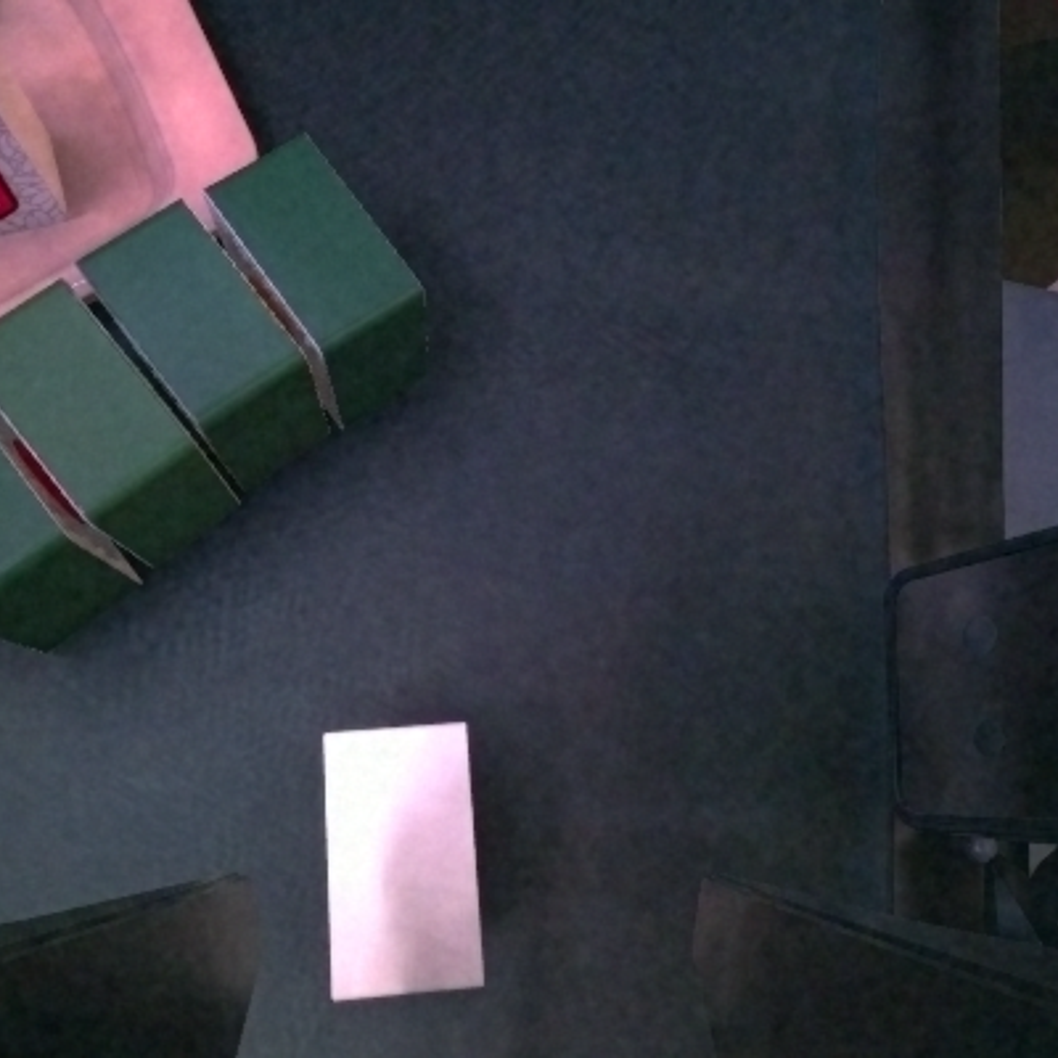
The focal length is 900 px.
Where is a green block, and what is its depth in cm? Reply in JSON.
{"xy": [268, 403], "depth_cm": 15.0}
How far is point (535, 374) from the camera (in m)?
0.189
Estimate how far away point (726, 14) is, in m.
0.215
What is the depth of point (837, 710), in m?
0.175
